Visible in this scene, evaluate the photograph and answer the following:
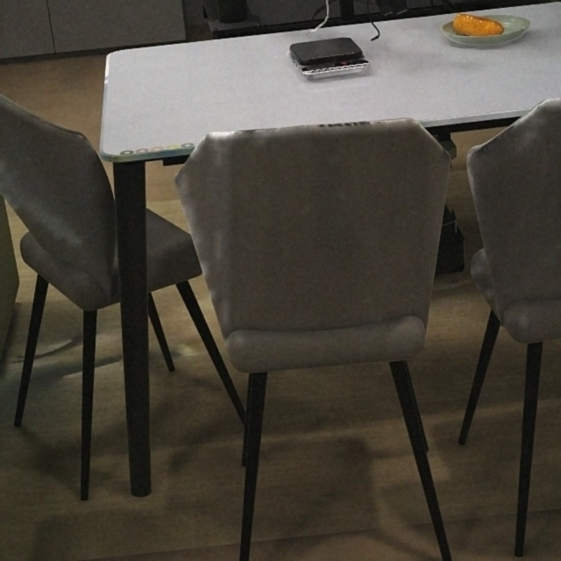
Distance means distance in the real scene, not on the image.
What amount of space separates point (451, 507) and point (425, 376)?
52.9 centimetres

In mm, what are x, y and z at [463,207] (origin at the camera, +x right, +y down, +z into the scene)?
(553, -222, 3976)

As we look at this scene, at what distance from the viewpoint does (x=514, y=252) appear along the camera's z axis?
7.364 ft

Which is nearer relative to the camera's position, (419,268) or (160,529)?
(419,268)

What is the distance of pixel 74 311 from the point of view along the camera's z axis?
11.615 ft

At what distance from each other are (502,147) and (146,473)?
3.420 ft

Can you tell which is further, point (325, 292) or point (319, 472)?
point (319, 472)

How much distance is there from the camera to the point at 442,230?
11.249ft

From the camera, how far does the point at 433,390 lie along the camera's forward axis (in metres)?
2.988

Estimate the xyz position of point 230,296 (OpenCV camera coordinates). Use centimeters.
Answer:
(-8.7, 2.8, 225.6)

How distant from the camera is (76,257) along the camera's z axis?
101.28 inches

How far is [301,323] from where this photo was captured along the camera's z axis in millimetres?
2269

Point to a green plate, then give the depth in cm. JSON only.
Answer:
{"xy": [520, 26], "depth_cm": 287.5}

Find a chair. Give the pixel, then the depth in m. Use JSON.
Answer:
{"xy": [350, 226], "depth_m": 2.089}

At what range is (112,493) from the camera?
2.719 metres

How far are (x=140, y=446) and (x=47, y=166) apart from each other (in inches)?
23.81

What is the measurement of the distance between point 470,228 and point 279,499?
1.431m

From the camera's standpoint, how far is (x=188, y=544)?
2532mm

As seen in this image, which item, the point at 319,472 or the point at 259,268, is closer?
the point at 259,268
